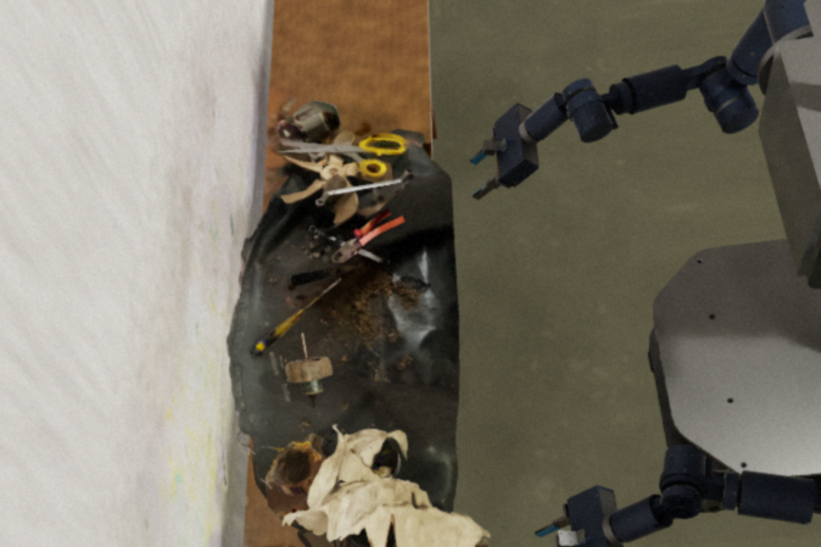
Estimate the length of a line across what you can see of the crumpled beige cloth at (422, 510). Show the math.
True span ≈ 33.2 cm
Endpoints: (319, 468), (486, 537)
Span in the image = √((486 - 319)² + (537 - 468)²) = 181 px
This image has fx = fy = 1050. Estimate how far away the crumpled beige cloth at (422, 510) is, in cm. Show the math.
Distance from the camera = focal length · true span / span in the image = 1050 · 33.2 / 181 = 192.6 cm
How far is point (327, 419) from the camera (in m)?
2.086
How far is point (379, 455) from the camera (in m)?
1.974
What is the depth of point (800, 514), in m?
1.637
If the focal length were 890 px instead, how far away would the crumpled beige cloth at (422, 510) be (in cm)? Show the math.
Distance from the camera = focal length · true span / span in the image = 890 · 33.2 / 181 = 163.2 cm
